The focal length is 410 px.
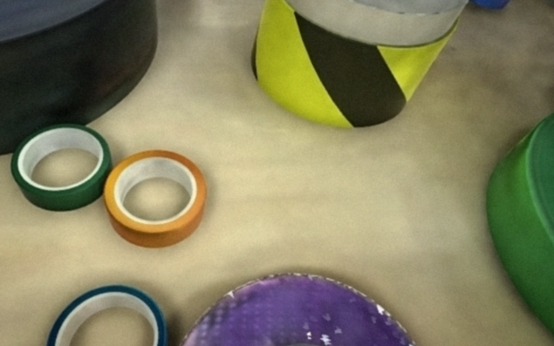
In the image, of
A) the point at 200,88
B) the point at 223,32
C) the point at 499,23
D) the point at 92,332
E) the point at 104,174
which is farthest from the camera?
the point at 499,23

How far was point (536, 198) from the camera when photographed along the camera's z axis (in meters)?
0.152

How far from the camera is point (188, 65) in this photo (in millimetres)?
197

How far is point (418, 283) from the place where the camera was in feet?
0.503

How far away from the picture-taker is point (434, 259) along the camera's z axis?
0.161 metres

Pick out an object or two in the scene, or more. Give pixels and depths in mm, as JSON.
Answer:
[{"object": "small dark green tape", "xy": [67, 139], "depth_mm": 153}, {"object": "small orange tape", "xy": [188, 224], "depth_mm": 138}, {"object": "small blue tape", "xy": [64, 322], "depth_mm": 113}]

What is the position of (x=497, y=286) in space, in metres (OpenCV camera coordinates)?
(0.083, 0.043, 0.159)

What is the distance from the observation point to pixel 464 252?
165mm

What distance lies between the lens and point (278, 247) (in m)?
0.151

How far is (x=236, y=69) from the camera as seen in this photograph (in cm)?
20.2

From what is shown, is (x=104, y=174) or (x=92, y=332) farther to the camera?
(x=104, y=174)

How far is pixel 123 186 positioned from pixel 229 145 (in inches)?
1.88

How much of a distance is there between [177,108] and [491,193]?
0.458ft

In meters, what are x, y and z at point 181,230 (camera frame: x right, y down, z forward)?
(-0.032, 0.019, 0.138)

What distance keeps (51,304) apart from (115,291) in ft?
0.075

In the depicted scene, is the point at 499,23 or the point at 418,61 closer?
the point at 418,61

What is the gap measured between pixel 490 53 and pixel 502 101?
4.2cm

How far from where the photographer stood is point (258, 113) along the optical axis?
0.188 metres
